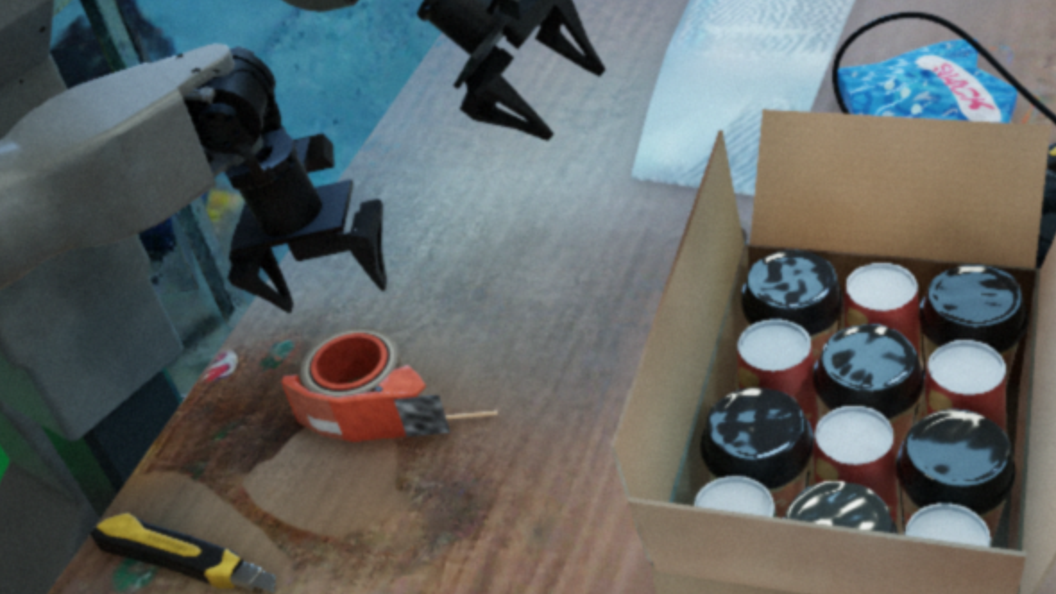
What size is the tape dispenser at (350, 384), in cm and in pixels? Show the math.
Physical size ≈ 12.8 cm
Edge pixels: (284, 391), (420, 378)
Size in pixels = √((420 - 284)² + (391 - 378)²) = 137 px
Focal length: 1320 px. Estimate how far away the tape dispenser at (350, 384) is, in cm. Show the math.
Depth = focal length · physical size / size in pixels = 1320 · 12.8 / 137 = 123.3 cm
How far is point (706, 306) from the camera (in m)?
1.026
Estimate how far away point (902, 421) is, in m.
1.019
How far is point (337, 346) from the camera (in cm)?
124.2
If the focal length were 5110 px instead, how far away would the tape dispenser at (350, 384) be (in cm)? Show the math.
Depth = focal length · physical size / size in pixels = 5110 · 12.8 / 137 = 477.4 cm
